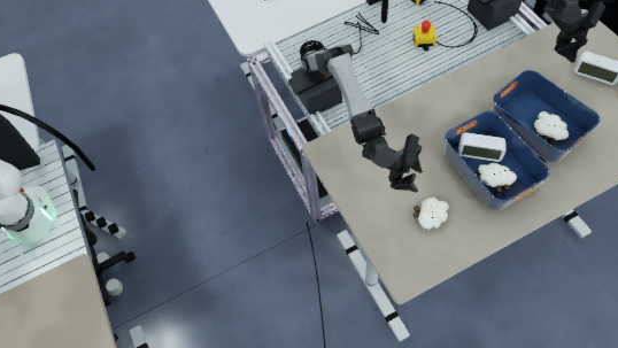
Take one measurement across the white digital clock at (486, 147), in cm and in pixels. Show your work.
Actual size ≈ 13.6 cm
Edges: (459, 143), (505, 150)
Size in the image = √((505 − 459)² + (150 − 143)²) = 47 px
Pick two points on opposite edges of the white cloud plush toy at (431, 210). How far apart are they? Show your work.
Actual size ≈ 8.6 cm
Edges: (423, 200), (441, 224)
Size in the image = √((441 − 423)² + (224 − 200)²) = 30 px
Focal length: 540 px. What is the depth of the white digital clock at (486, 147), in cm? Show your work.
Distance = focal length × actual size / size in the image = 540 × 13.6 / 47 = 156.3 cm
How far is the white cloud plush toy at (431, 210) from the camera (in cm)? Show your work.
Distance = focal length × actual size / size in the image = 540 × 8.6 / 30 = 154.8 cm
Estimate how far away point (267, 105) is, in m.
2.524
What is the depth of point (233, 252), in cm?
261.1
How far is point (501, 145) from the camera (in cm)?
166.4
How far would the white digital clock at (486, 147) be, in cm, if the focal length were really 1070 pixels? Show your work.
Distance = focal length × actual size / size in the image = 1070 × 13.6 / 47 = 309.6 cm
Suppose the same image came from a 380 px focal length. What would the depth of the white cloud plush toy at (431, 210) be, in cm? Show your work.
Distance = focal length × actual size / size in the image = 380 × 8.6 / 30 = 108.9 cm
